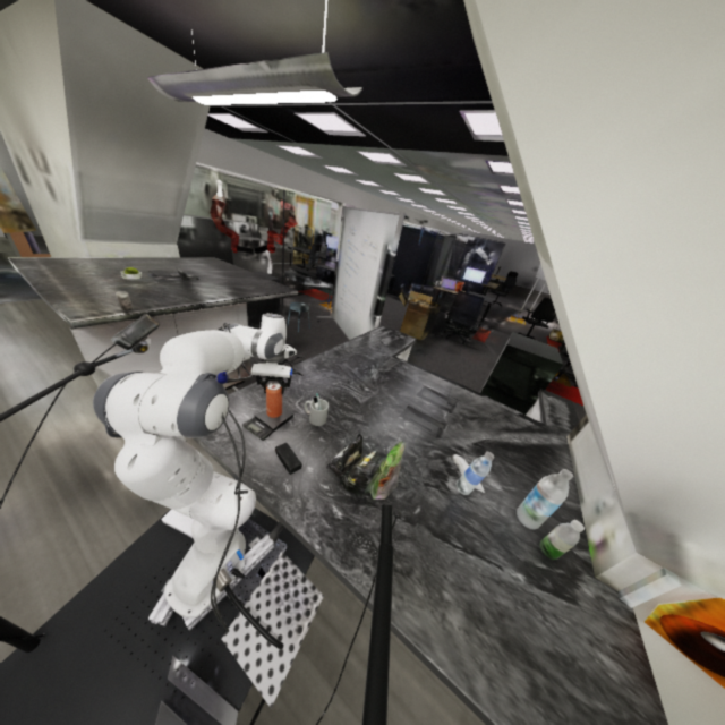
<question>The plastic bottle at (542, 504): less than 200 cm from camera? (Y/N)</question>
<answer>Y</answer>
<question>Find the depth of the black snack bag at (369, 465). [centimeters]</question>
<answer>about 81.2 cm</answer>
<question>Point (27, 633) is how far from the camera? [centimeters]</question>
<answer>about 60.2 cm</answer>
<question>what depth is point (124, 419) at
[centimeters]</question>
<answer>about 41.0 cm</answer>
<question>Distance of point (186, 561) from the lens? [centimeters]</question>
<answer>about 70.2 cm</answer>
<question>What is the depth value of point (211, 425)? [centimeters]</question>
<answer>about 43.6 cm</answer>
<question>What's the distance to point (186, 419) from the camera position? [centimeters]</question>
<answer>about 40.6 cm</answer>
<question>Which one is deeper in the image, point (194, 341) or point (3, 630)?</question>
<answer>point (3, 630)</answer>
